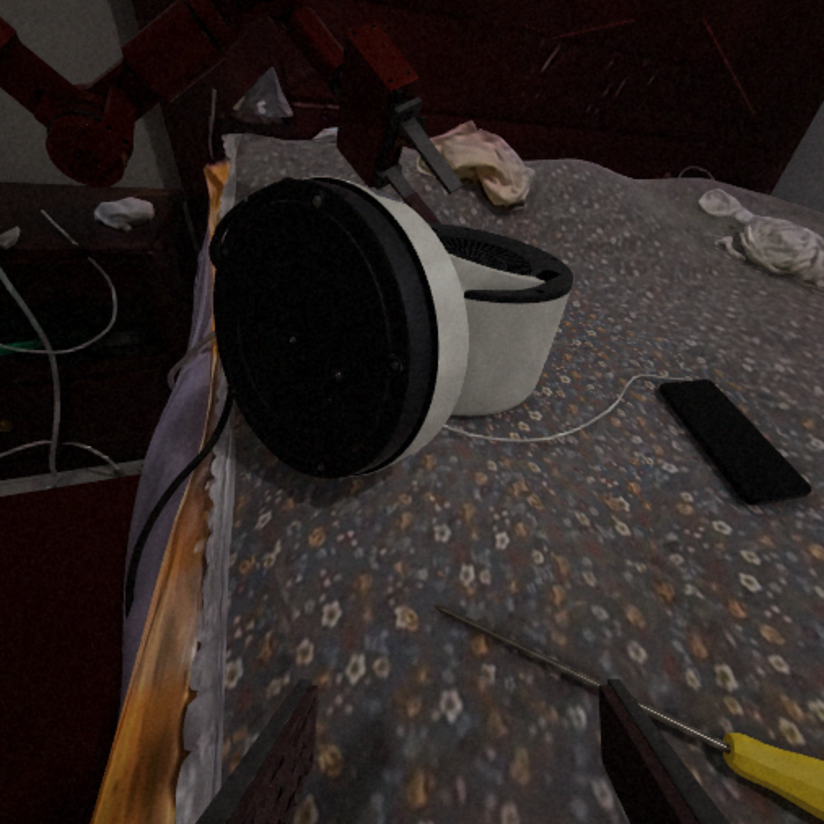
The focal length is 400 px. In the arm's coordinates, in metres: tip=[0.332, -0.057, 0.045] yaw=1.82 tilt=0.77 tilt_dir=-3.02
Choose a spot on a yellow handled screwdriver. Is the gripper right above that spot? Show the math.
Yellow handled screwdriver: pixel (811, 779)
Going straight down, the gripper lands at: (425, 791)
Error right in the image ≈ 0.177 m
Error up in the image ≈ 0.003 m
Image right, in the arm's axes = (cos(yaw), sin(yaw)) = (cos(1.82), sin(1.82)) = (-0.247, 0.969)
Image up, in the arm's axes = (-sin(yaw), cos(yaw)) = (-0.969, -0.247)
Move = error right × image right + error up × image up = 0.177 × (-0.247, 0.969) + 0.003 × (-0.969, -0.247) = (-0.047, 0.171) m
New position = tip + move = (0.332, -0.057) + (-0.047, 0.171) = (0.285, 0.114) m
Length of the move = √((-0.047)² + 0.171²) = 0.177 m
Lined up (within 0.02 m)? 0.177 ≥ 0.02, so no
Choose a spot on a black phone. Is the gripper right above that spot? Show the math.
Black phone: pixel (743, 464)
Going straight down, the gripper lands at: (425, 791)
Error right in the image ≈ 0.277 m
Error up in the image ≈ 0.210 m
Image right, in the arm's axes = (cos(yaw), sin(yaw)) = (cos(1.82), sin(1.82)) = (-0.247, 0.969)
Image up, in the arm's axes = (-sin(yaw), cos(yaw)) = (-0.969, -0.247)
Move = error right × image right + error up × image up = 0.277 × (-0.247, 0.969) + 0.210 × (-0.969, -0.247) = (-0.272, 0.217) m
New position = tip + move = (0.332, -0.057) + (-0.272, 0.217) = (0.060, 0.160) m
Length of the move = √((-0.272)² + 0.217²) = 0.348 m
Lined up (within 0.02 m)? 0.348 ≥ 0.02, so no
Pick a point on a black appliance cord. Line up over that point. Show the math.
Black appliance cord: pixel (157, 507)
Going straight down, the gripper lands at: (425, 791)
Error right in the image ≈ -0.225 m
Error up in the image ≈ 0.169 m
Image right, in the arm's axes = (cos(yaw), sin(yaw)) = (cos(1.82), sin(1.82)) = (-0.247, 0.969)
Image up, in the arm's axes = (-sin(yaw), cos(yaw)) = (-0.969, -0.247)
Move = error right × image right + error up × image up = -0.225 × (-0.247, 0.969) + 0.169 × (-0.969, -0.247) = (-0.108, -0.260) m
New position = tip + move = (0.332, -0.057) + (-0.108, -0.260) = (0.224, -0.317) m
Length of the move = √((-0.108)² + (-0.260)²) = 0.282 m
Lined up before moving (within 0.02 m)? 0.282 ≥ 0.02, so no
